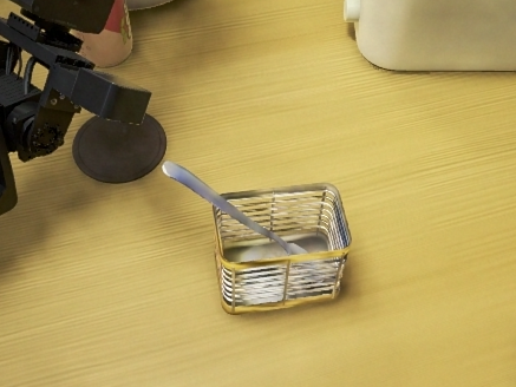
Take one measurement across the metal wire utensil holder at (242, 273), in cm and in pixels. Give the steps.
Real size ≈ 12.1 cm
Edges: (215, 255), (351, 240)
Size in the image = √((351 − 215)² + (255 − 240)²) = 137 px
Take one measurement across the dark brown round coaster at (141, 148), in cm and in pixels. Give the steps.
Real size ≈ 9.9 cm
Edges: (72, 151), (166, 147)
Size in the image = √((166 − 72)² + (151 − 147)²) = 94 px
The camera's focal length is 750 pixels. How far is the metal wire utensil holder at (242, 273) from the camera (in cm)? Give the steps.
Depth = focal length × real size / size in the image = 750 × 12.1 / 137 = 66.2 cm
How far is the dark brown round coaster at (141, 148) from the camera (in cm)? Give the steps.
Depth = focal length × real size / size in the image = 750 × 9.9 / 94 = 79.0 cm
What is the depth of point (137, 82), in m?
0.86
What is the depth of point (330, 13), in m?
0.94
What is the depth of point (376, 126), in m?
0.84
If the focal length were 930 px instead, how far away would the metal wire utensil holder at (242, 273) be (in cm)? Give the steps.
Depth = focal length × real size / size in the image = 930 × 12.1 / 137 = 82.1 cm
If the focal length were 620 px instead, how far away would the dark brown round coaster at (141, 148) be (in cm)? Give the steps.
Depth = focal length × real size / size in the image = 620 × 9.9 / 94 = 65.3 cm
